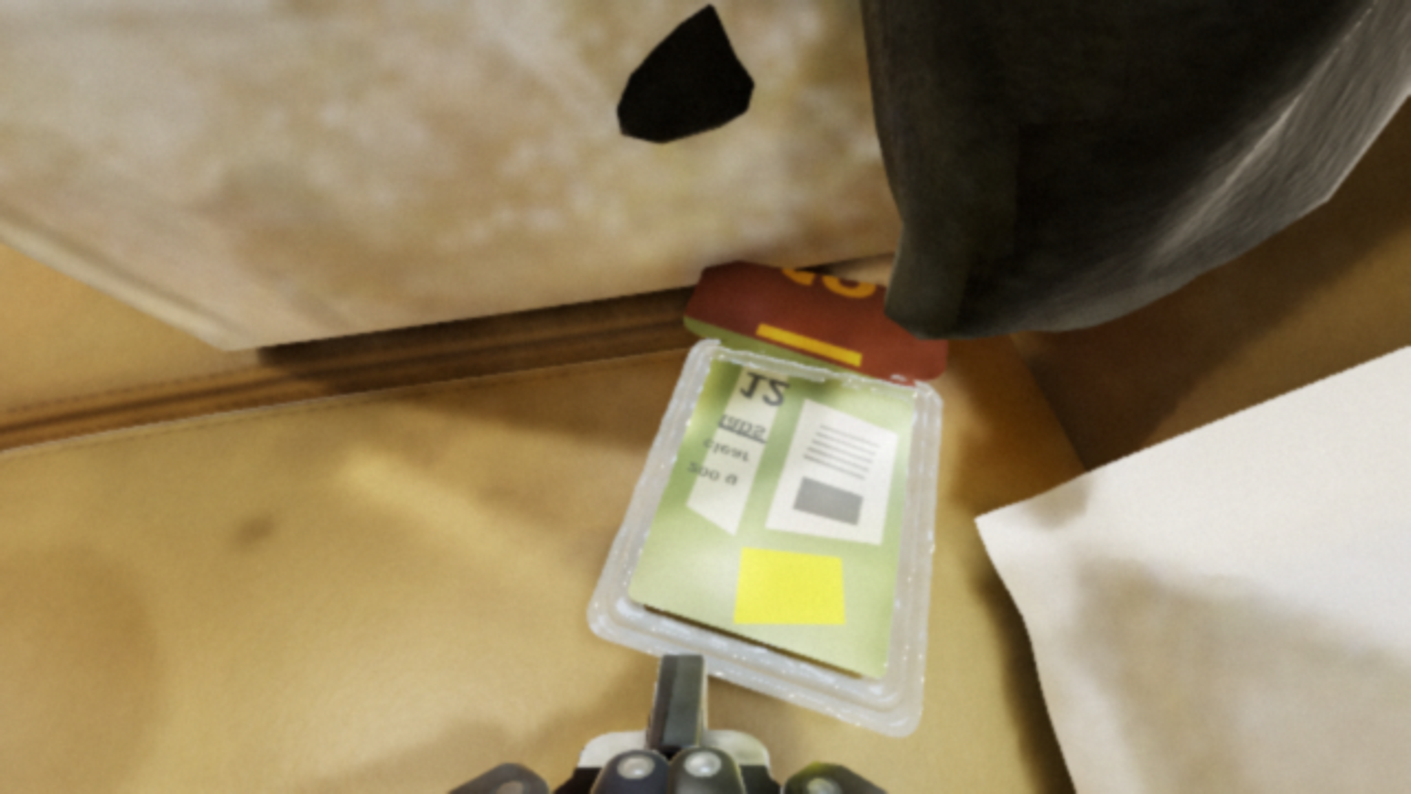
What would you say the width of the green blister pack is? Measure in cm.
8.8 centimetres

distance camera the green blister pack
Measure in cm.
14.3 centimetres

